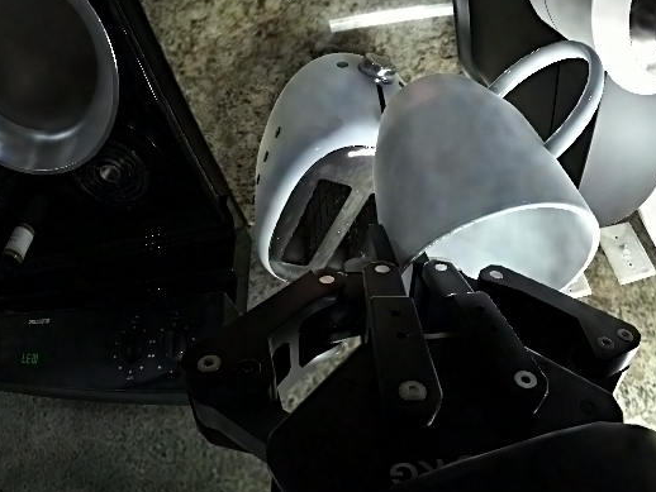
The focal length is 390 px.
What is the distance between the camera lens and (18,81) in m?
0.37

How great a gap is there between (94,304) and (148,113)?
0.38m

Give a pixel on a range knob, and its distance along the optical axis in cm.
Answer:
[170,340], 49.7 cm

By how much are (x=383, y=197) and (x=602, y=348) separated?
0.11 metres

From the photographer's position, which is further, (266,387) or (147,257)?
(147,257)

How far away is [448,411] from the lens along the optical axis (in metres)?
0.07

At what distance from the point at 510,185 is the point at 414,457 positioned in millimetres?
92

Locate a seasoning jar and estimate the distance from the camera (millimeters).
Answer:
(14, 251), 561 millimeters

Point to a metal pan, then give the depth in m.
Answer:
(39,82), 0.380 m

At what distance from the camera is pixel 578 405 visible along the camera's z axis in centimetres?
7.2

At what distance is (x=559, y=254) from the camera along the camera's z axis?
168 mm

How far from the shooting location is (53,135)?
446mm

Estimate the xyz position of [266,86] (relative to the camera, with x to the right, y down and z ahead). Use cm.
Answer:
(-8.5, -22.0, 50.6)

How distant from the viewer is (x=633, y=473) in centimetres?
3.1

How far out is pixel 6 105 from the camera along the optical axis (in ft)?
1.29

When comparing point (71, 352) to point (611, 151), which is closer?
point (611, 151)

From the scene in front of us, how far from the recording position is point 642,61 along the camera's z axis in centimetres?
17.2

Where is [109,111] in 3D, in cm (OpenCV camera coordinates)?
(-26.4, -16.0, 40.2)

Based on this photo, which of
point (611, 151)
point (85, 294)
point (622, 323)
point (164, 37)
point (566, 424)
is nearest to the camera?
point (566, 424)

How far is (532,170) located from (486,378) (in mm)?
80

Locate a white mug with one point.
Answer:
(447, 132)
